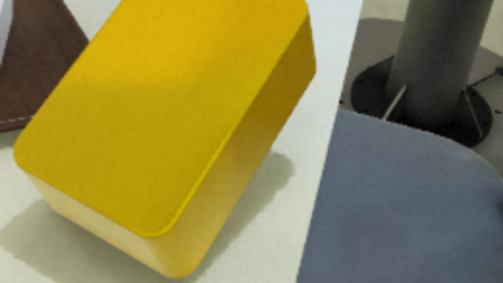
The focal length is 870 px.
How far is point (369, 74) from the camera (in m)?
1.612
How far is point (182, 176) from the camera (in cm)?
57.3
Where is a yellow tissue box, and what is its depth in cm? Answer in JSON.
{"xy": [126, 118], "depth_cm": 60.6}
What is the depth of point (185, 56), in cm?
62.5
